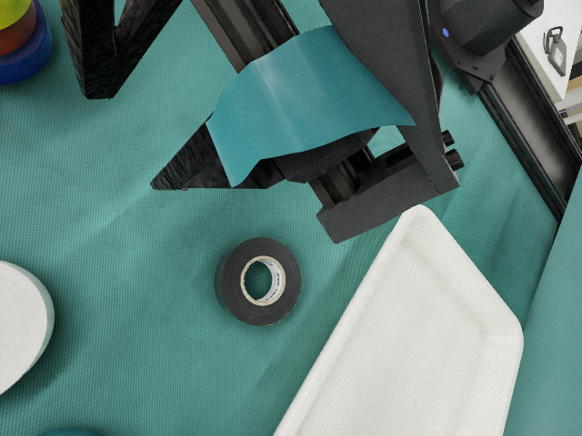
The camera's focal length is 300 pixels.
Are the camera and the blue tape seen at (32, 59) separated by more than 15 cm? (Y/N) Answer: Y
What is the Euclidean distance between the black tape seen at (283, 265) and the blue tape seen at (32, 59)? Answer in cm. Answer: ~21.2 cm
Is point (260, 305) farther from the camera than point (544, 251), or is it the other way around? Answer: Point (544, 251)
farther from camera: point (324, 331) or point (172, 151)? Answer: Point (324, 331)
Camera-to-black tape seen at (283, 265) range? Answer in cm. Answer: ~23.9 cm
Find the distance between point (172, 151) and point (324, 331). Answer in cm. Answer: ~20.0 cm
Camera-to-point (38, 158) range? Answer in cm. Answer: ~19.2 cm
